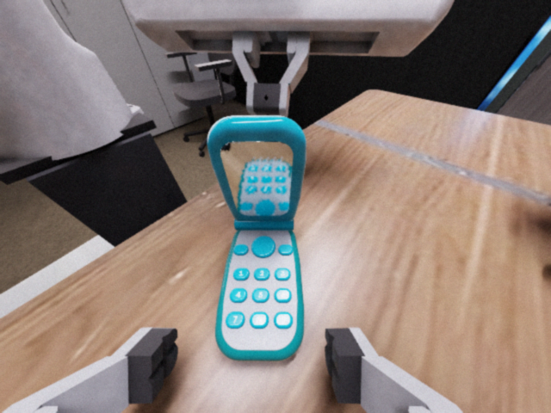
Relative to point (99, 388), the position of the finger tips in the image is higher.
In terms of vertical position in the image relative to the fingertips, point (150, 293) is further up.
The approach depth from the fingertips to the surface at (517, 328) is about 1in.
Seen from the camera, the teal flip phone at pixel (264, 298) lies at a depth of 4in.
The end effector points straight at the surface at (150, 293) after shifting 3in to the left and 0in up.
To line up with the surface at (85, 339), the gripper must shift left.
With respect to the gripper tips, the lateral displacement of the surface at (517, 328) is 6in to the right.
